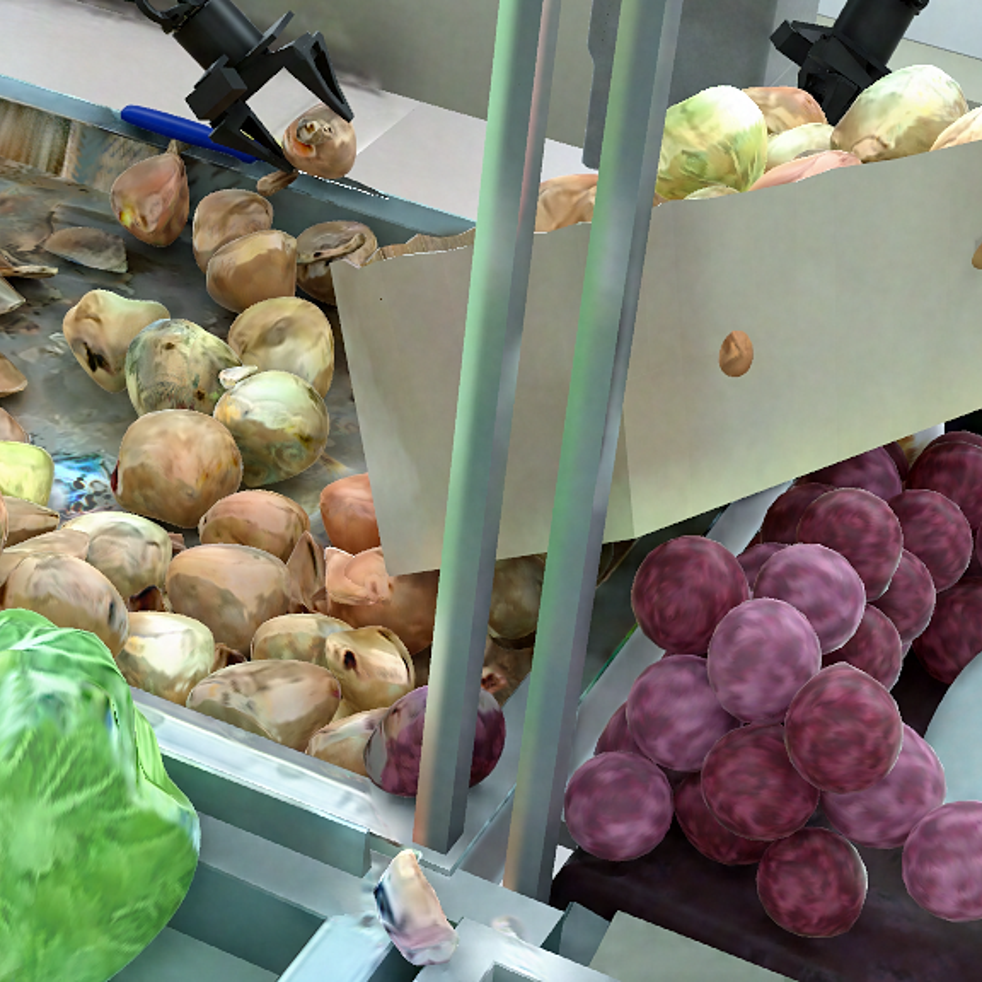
1. What distance is the onion at (304, 144) from the camera at? Report lengths in m.
2.39
2. Looking at the picture, what's the actual width of the onion at (304, 144)? Report lengths in m.
0.06
